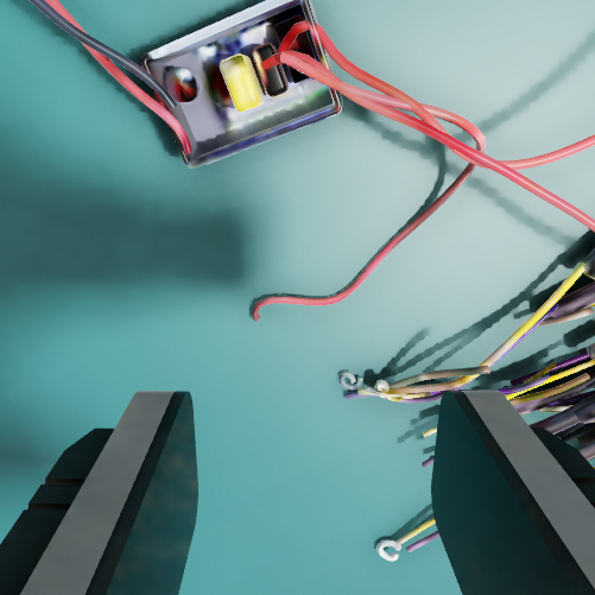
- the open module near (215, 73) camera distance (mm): 135
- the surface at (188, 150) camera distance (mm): 123
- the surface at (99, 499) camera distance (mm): 51
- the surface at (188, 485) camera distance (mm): 73
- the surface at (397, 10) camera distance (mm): 137
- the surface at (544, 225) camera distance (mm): 157
